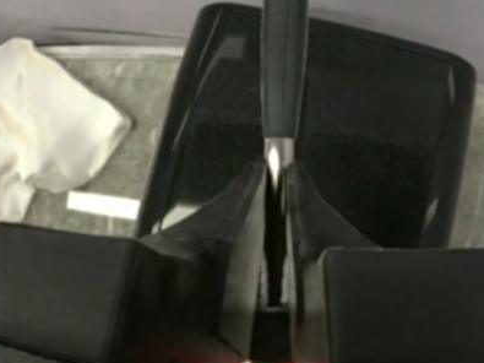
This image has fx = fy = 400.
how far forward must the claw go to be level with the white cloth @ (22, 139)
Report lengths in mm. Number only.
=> 141
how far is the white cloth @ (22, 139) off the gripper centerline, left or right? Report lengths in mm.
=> left by 312
